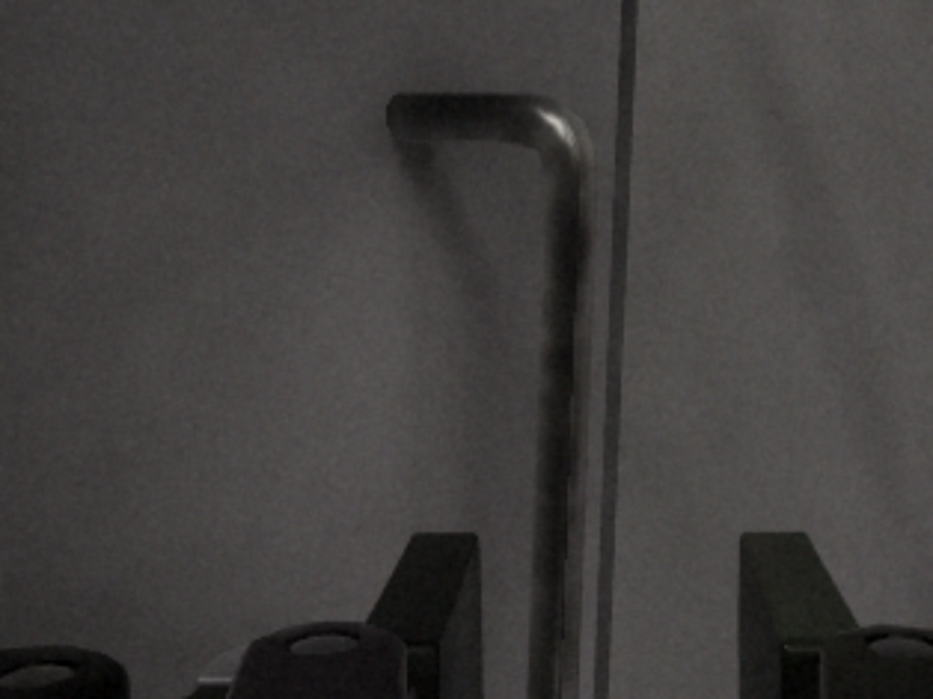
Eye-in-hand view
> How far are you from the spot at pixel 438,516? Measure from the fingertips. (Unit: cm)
8.1 centimetres
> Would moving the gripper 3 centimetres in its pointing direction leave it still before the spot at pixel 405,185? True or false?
true
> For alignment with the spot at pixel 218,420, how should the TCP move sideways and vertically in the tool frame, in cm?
5.2 centimetres to the left, 1.7 centimetres up
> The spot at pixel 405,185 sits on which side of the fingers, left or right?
left
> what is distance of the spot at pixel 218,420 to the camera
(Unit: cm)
17.7 centimetres
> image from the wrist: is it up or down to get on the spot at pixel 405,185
up
